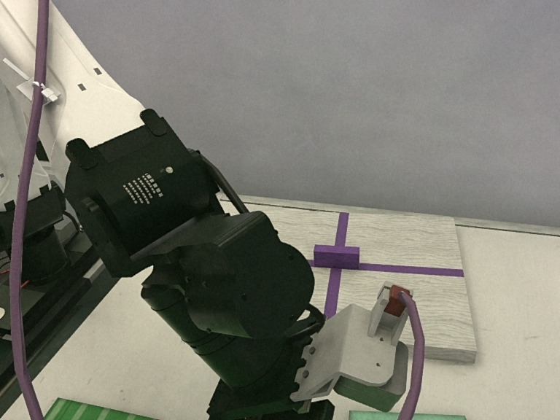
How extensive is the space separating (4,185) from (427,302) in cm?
47.5

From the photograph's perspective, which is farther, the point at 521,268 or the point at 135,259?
the point at 521,268

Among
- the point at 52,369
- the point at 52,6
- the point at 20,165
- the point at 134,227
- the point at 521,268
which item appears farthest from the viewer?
the point at 521,268

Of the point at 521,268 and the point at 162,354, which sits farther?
the point at 521,268

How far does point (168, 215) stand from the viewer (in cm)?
30.3

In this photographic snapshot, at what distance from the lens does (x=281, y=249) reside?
266mm

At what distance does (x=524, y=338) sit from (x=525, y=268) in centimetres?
11.9

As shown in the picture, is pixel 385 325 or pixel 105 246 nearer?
pixel 105 246

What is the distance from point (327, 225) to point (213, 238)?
436 mm

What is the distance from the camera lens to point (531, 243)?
2.107 ft

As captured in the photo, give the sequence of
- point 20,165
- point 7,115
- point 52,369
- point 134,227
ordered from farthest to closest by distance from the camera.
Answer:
point 52,369, point 20,165, point 7,115, point 134,227

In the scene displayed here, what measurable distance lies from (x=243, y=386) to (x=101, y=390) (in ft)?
0.797

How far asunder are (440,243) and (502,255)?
0.083 meters

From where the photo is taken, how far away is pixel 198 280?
27.5 centimetres

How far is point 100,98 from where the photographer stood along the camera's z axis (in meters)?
0.302

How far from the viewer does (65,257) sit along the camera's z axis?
63.0 cm

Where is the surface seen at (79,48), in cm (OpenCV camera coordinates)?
(-13.0, -10.5, 31.0)

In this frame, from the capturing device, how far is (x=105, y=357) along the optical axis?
0.539 m

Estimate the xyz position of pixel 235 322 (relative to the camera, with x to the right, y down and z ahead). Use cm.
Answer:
(-2.3, 5.8, 24.7)

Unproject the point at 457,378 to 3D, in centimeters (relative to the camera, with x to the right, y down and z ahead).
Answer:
(17.9, 17.0, 48.0)

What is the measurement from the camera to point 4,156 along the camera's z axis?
0.476 m

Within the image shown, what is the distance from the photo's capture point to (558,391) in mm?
459

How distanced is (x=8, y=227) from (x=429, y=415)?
0.479 metres
